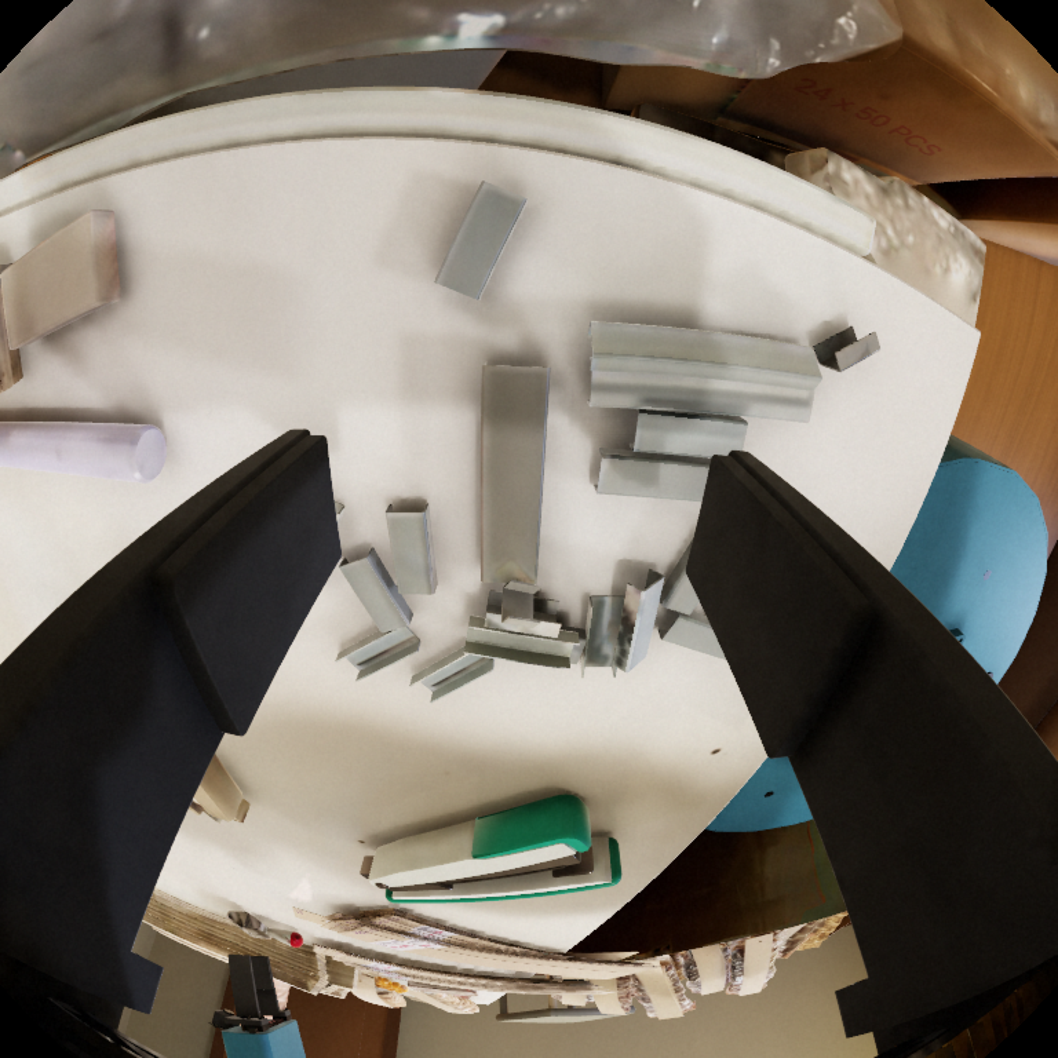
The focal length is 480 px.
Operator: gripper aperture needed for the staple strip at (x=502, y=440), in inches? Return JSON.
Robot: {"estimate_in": 0.5}
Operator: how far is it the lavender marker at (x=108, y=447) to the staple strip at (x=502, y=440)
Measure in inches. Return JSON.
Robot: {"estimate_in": 3.9}
